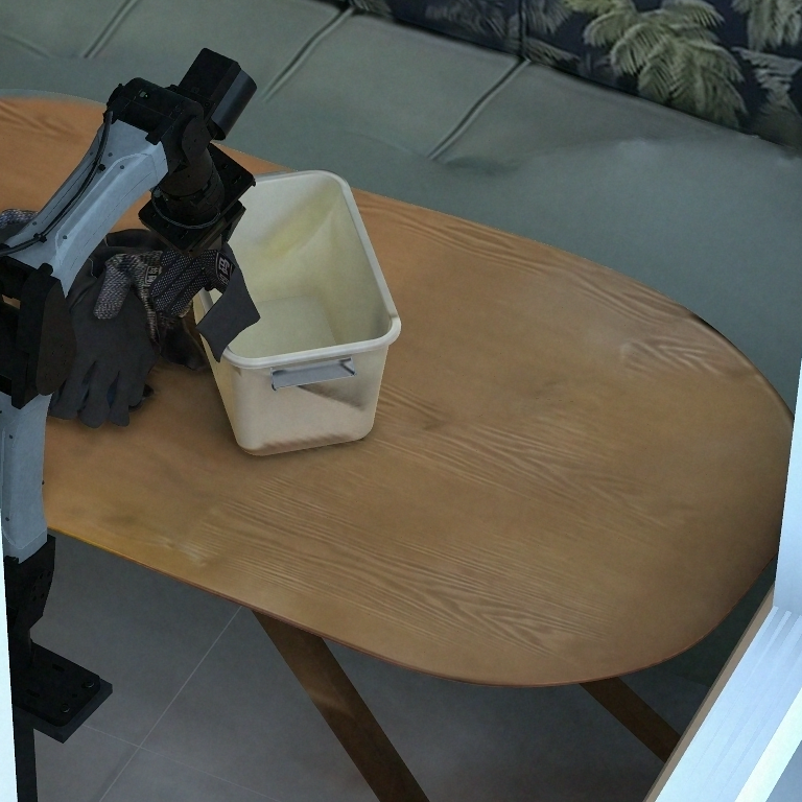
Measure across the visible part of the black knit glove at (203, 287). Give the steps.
Real size ≈ 11.5 cm
Endpoints: (164, 251), (246, 327)
Apparent size = sqrt((246 - 164)^2 + (327 - 251)^2) = 112 px
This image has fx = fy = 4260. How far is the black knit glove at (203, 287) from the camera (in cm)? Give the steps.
Depth = focal length * real size / apparent size = 4260 * 11.5 / 112 = 437.4 cm
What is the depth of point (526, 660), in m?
4.12
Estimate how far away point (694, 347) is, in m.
4.45
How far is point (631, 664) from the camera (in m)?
4.12
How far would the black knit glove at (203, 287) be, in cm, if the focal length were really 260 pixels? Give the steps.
Depth = focal length * real size / apparent size = 260 * 11.5 / 112 = 26.7 cm
